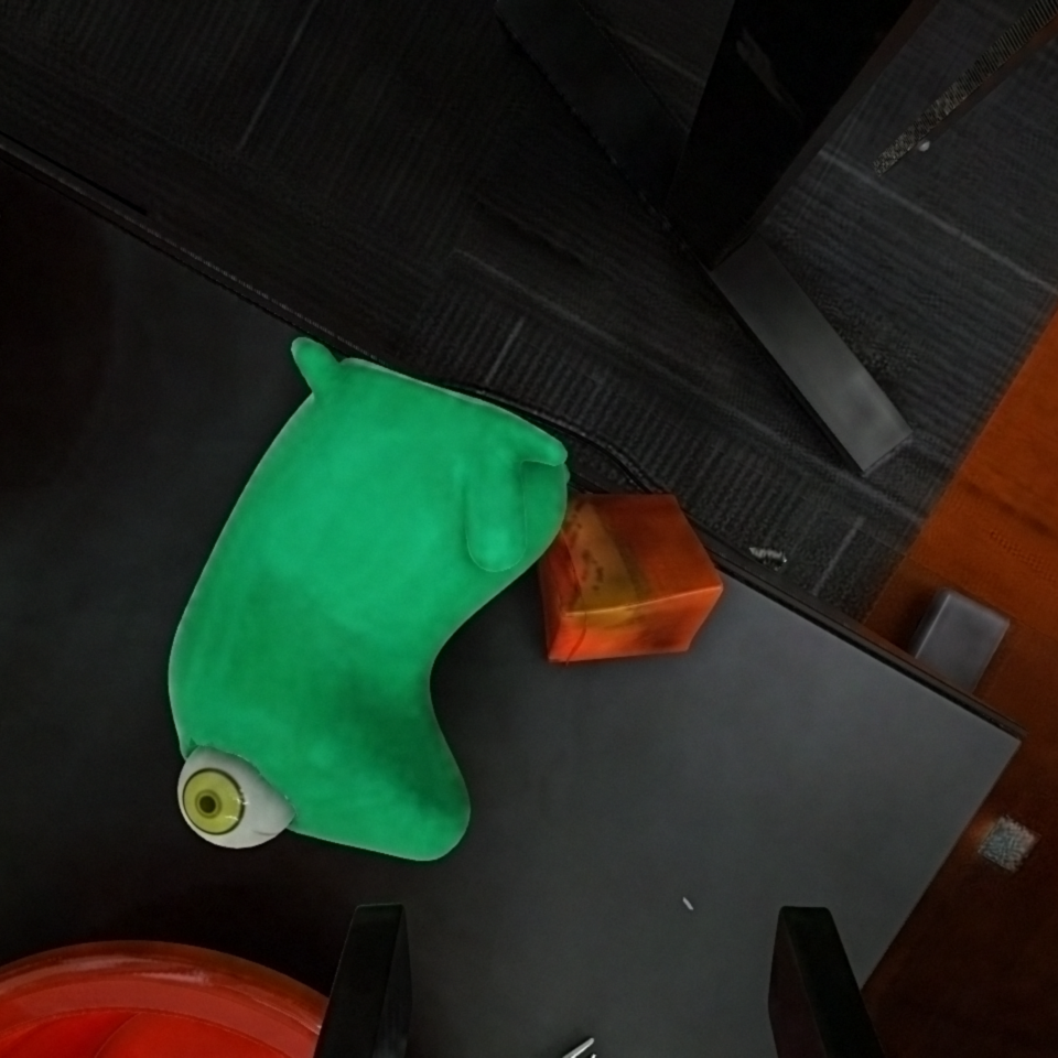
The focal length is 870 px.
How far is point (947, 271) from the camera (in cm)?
94.3
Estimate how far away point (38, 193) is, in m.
0.244
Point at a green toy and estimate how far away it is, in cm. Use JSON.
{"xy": [362, 760], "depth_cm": 19.6}
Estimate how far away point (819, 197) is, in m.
0.942
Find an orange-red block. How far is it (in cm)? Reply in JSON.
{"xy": [619, 605], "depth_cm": 20.6}
